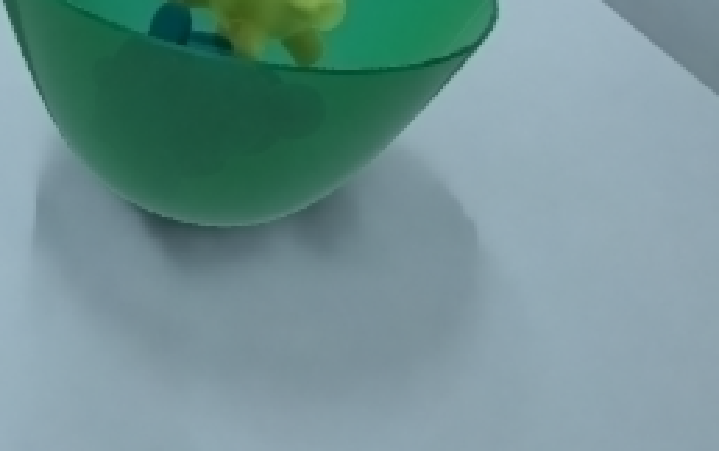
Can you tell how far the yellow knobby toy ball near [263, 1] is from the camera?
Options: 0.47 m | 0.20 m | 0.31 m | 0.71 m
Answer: 0.20 m
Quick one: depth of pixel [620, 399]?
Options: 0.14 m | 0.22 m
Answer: 0.22 m
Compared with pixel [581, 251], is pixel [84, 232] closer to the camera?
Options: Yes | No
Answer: Yes
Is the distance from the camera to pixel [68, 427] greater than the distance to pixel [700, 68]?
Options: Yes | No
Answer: No
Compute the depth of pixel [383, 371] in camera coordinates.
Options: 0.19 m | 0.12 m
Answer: 0.19 m
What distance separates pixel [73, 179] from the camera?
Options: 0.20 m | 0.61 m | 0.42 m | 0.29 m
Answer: 0.20 m
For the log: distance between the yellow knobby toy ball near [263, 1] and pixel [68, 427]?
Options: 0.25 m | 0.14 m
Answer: 0.14 m
